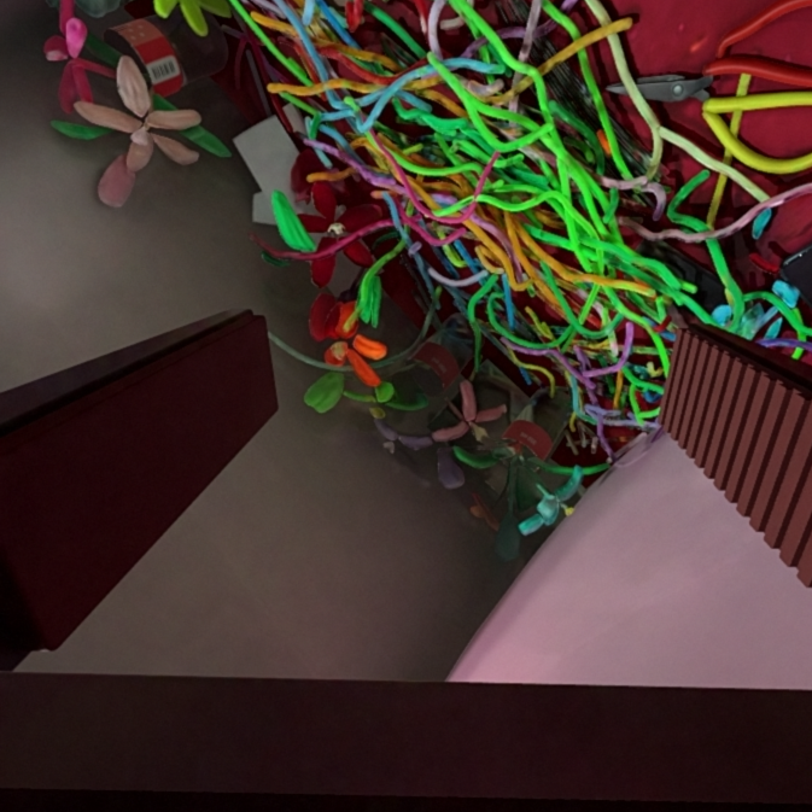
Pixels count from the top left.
Q: What's the sideways correction so the jaws line up with the long green strand seen at (496, 146), in centimeters? Answer in a sentence.
A: The left/right displacement of the long green strand seen at (496, 146) relative to the tool tip is 2.4 centimeters to the right.
Q: What lateral offset do the fingertips have to make up to be aligned with the pink strand seen at (483, 182), in centimeters? Answer in a sentence.
A: The lateral offset of the pink strand seen at (483, 182) from the gripper fingertips is 1.4 centimeters to the right.
Q: Up or down, and how much, to bring the fingers in line with the long green strand seen at (496, 146) in the wrist camera picture, in centimeters? Answer in a sentence.
A: From the hand camera's perspective, the long green strand seen at (496, 146) is offset from the gripper centerline by 7.5 centimeters up.
Q: Would the gripper have to move left or right to meet pixel (525, 286)? Answer in a sentence.
A: To bring the tool in line with pixel (525, 286), nudge it right.
Q: Looking at the gripper, is pixel (722, 171) off to its left or its right? Answer in a sentence.
A: The lateral correction needed for pixel (722, 171) is to the right.
Q: Along the approach vector, what's the offset from the TCP to the pink strand seen at (483, 182), in centimeters? Answer in a sentence.
A: In the pointing direction, the distance still to close between the jaws and the pink strand seen at (483, 182) is 35.0 centimeters.
